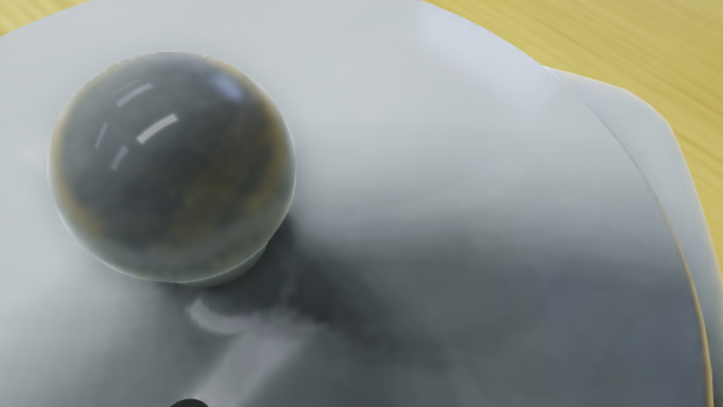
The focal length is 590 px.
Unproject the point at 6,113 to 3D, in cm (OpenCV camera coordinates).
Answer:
(-2.0, -0.5, 3.5)

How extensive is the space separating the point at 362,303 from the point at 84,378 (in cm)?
1.2

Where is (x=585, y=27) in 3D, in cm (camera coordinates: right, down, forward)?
(6.0, -4.7, 15.4)

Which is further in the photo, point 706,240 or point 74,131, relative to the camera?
point 706,240

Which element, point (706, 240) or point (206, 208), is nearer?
point (206, 208)

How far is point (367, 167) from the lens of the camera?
0.032 m

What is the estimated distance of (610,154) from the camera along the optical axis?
3.5 centimetres

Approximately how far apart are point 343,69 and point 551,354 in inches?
0.80

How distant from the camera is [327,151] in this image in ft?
0.105

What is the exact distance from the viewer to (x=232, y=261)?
0.073ft

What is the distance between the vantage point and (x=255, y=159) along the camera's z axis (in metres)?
0.021

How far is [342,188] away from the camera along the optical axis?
0.101ft

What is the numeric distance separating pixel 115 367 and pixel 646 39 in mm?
161

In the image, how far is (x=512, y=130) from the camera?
0.113 feet

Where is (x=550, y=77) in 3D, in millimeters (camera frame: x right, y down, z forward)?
(13, -8, 39)

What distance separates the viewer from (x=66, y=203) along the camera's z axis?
2.1 centimetres

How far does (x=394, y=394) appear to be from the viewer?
2.5cm
